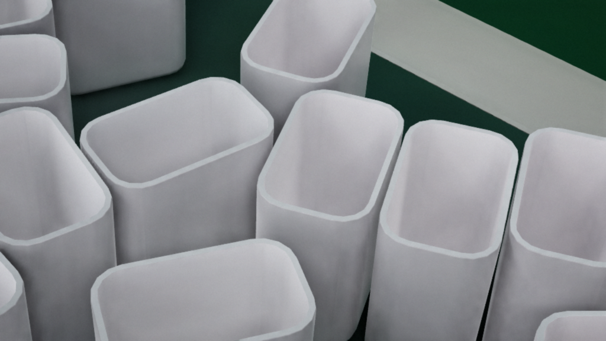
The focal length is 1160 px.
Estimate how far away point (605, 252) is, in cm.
28.9
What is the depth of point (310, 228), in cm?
25.8
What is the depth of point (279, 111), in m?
0.299
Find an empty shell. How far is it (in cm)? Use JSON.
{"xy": [434, 212], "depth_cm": 29.9}
